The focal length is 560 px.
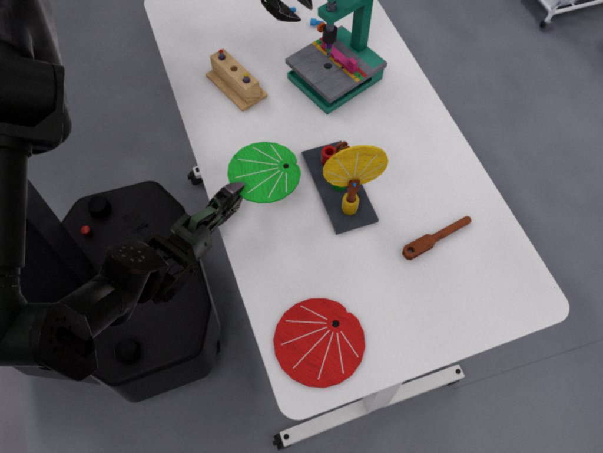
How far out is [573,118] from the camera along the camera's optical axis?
2353 millimetres

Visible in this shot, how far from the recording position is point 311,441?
5.633 feet

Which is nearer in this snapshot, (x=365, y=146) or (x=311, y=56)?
(x=365, y=146)

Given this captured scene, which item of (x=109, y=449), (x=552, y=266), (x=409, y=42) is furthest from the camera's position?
(x=409, y=42)

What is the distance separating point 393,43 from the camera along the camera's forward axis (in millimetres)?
1450

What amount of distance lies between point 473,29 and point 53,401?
230.6 centimetres

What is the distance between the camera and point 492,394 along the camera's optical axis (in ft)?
5.877

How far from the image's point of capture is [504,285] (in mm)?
1123

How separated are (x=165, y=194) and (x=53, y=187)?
2.152 ft

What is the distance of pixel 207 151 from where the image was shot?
1.283 metres

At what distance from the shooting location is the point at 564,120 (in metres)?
2.347

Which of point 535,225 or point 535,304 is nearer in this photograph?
point 535,304

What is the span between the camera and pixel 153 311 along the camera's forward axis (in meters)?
1.577

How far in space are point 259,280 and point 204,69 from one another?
1.951 feet

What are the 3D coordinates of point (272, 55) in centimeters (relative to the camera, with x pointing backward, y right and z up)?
(-142.9, -7.3, 43.3)

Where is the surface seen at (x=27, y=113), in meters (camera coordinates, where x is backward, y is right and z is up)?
(-0.680, -0.331, 0.136)

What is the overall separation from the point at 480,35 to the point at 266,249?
1.923m

